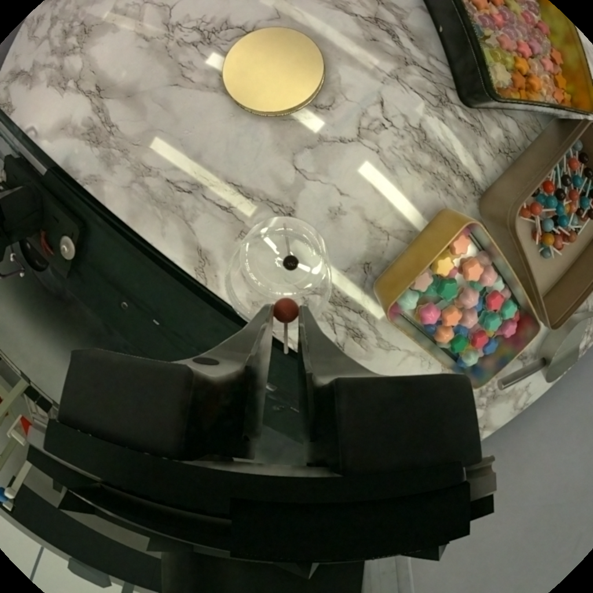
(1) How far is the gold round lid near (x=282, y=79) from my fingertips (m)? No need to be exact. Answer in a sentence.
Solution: Measured from the fingertips, the gold round lid near (x=282, y=79) is 0.17 m away.
